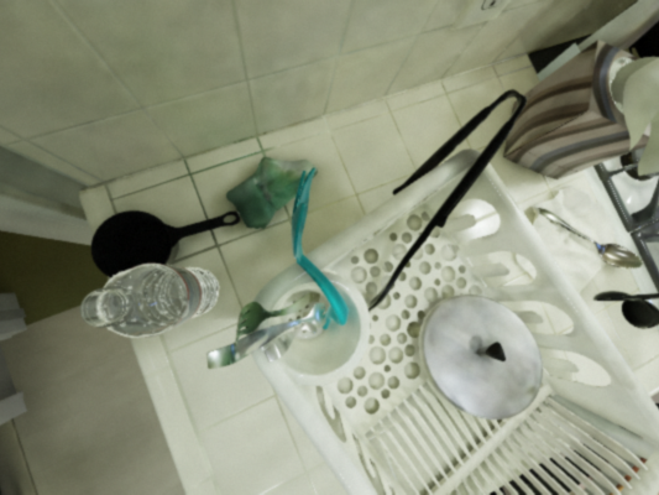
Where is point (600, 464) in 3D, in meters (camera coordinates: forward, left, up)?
(0.338, -0.332, -0.267)

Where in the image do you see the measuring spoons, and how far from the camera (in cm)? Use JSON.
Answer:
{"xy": [637, 305], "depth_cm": 39.1}

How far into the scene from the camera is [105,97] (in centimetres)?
22.5

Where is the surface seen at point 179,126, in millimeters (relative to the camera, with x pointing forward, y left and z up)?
(301, 181, 145)

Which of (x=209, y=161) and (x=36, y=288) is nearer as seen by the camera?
(x=209, y=161)

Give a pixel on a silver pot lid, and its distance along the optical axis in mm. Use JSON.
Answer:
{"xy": [485, 359], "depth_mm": 346}

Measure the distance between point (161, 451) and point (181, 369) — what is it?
1.173 m

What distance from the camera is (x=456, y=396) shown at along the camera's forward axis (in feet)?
1.092

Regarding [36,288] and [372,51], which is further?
[36,288]

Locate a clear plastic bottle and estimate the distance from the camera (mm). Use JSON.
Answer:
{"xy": [130, 292], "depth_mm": 171}

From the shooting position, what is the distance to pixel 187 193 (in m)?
0.359

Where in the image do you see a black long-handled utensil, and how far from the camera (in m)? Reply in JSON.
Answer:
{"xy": [433, 163], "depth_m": 0.305}

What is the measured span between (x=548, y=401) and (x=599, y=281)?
22.7 cm

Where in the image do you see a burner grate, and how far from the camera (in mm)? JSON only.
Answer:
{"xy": [646, 233], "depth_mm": 495}

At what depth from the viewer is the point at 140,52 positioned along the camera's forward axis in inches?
7.97

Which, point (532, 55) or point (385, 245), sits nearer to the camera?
point (385, 245)

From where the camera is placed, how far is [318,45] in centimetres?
27.4

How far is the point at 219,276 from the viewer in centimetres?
35.5

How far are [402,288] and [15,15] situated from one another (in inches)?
17.06

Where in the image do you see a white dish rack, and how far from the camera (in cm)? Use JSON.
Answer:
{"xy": [346, 347], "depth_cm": 28.9}

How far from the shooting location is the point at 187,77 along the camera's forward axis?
0.795 ft

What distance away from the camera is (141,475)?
1.065 m

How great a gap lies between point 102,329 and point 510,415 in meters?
1.457
